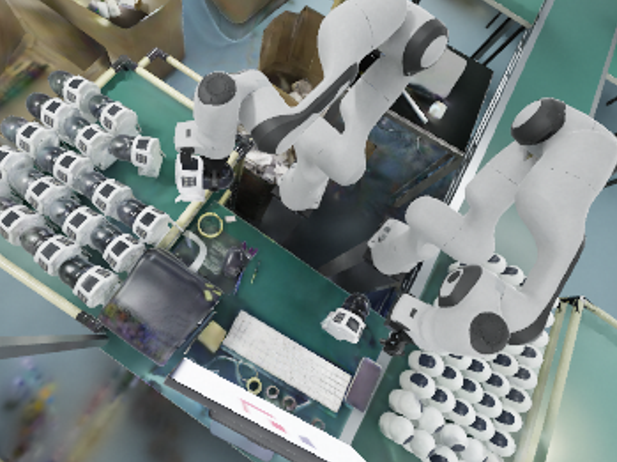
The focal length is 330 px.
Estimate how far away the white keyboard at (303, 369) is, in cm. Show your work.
Real span ≈ 42.2 cm
Endpoints: (231, 327), (344, 394)
Apparent span = √((344 − 231)² + (394 − 327)²) = 131 px
Depth = focal length × real span / apparent span = 330 × 42.2 / 131 = 106.3 cm
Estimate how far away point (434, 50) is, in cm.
68.8
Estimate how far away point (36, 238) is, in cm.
89.4
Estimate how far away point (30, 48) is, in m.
1.946
